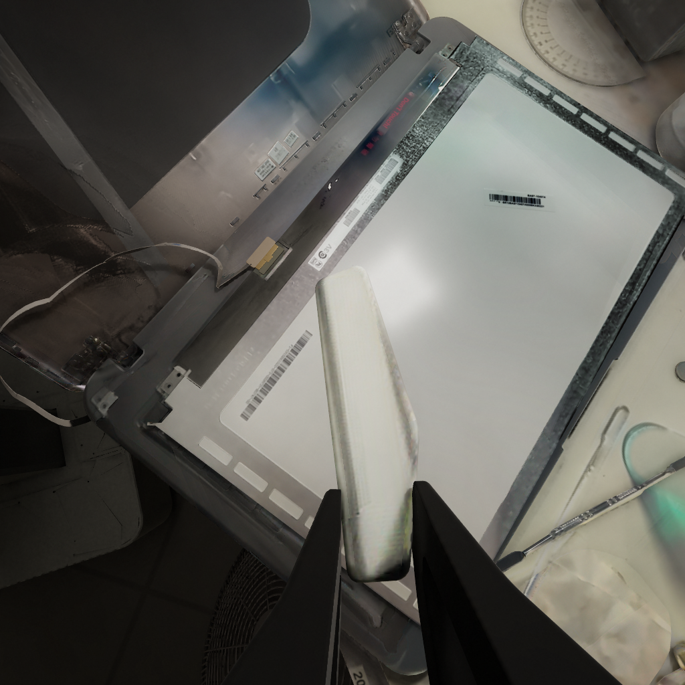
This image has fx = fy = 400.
Relative to the camera, is the double ended spudger at (629, 494) nearer than the protractor at (586, 41)? Reply YES or NO.
YES
Find which of the flat cable at (55, 294) and the point at (399, 437) lies farther from the camera.
The flat cable at (55, 294)
Check: the display cable connector at (260, 256) nearer than 16 cm to camera? Reply YES or NO.
NO
Say the depth of the point at (452, 527). I need it in centimetres.
About 7.1 cm
camera to the fan at (245, 619) longer than camera to the point at (221, 487)? Reply YES or NO.
YES
How far are the point at (127, 385) and the display cable connector at (260, 256) from each other? I need it in centimetres.
About 11.0 cm
In this picture, how far from the camera is the point at (127, 385)? I need it in centimetres.
About 23.5 cm
i need the depth for the point at (604, 575)
I need it in centimetres.
About 24.7 cm
